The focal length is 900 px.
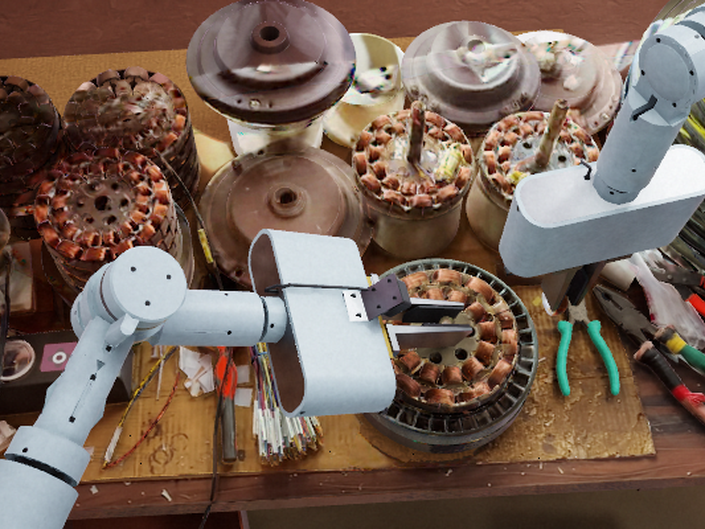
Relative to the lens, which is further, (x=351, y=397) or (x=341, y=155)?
(x=341, y=155)

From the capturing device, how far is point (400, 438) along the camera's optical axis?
82.7 centimetres

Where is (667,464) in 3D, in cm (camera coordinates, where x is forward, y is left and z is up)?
(84.0, -29.6, -18.8)

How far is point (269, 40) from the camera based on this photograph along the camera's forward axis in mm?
889

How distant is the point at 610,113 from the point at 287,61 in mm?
366

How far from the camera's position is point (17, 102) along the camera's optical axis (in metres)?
0.866

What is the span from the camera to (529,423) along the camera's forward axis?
0.854 meters

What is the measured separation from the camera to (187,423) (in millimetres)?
846

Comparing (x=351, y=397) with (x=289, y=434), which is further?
(x=289, y=434)

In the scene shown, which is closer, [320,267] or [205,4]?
[320,267]

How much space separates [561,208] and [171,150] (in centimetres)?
39.3

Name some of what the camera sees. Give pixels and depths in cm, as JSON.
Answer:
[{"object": "red handled wire cutter", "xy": [695, 279], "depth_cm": 91.4}, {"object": "motor cover", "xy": [303, 66], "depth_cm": 86.3}]

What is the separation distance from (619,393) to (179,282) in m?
0.483

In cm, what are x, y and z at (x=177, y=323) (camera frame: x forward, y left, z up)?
(64.7, 12.5, -4.2)

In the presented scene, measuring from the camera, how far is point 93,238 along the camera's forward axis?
777 mm

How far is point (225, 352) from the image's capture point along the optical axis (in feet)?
2.846

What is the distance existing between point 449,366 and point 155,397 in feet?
0.924

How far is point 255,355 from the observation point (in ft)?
2.867
